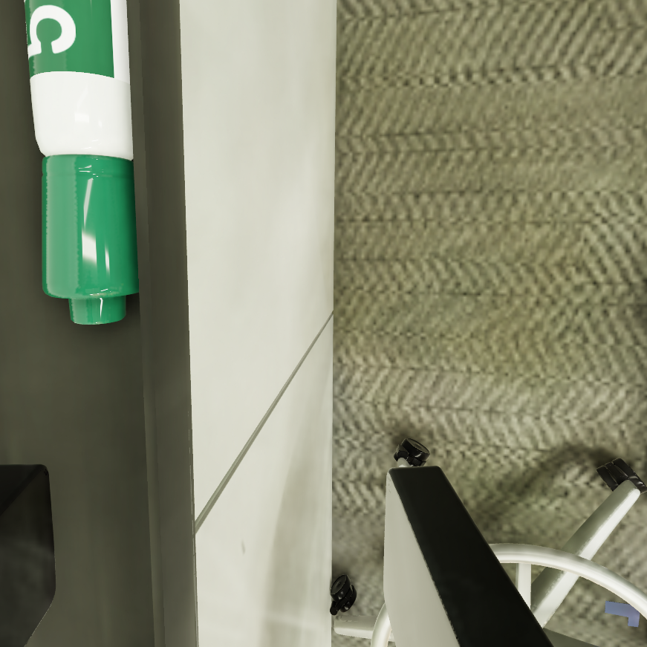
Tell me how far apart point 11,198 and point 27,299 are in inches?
0.88

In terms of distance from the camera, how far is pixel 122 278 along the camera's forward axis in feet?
0.255

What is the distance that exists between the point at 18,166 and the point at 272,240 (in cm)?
38.0

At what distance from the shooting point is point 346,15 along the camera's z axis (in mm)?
864

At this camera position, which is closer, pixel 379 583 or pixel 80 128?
pixel 80 128

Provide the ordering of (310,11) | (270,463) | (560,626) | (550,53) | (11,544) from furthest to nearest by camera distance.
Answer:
1. (560,626)
2. (550,53)
3. (310,11)
4. (270,463)
5. (11,544)

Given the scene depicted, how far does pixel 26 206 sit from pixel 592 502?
3.832 feet

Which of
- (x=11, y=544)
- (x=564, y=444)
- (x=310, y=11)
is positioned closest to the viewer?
(x=11, y=544)

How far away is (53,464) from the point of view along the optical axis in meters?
0.106

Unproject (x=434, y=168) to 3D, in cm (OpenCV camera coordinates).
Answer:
(21.9, -31.5, 90.7)

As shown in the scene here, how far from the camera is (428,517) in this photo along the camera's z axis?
0.056m

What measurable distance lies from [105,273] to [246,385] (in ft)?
1.104

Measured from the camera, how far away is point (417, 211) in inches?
36.65

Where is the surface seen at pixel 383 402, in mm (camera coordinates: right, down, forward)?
(128, 166, 1032)

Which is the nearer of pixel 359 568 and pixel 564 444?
pixel 564 444

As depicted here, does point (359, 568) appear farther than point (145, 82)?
Yes

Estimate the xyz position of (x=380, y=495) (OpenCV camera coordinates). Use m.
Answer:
(0.124, 0.378, 1.081)

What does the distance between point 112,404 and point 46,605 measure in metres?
0.041

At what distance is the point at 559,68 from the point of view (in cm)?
83.9

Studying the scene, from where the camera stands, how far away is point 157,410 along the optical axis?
84mm

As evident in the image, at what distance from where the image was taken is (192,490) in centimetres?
10.3

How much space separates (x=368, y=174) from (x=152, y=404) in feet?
2.996

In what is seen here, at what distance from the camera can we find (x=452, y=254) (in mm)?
941
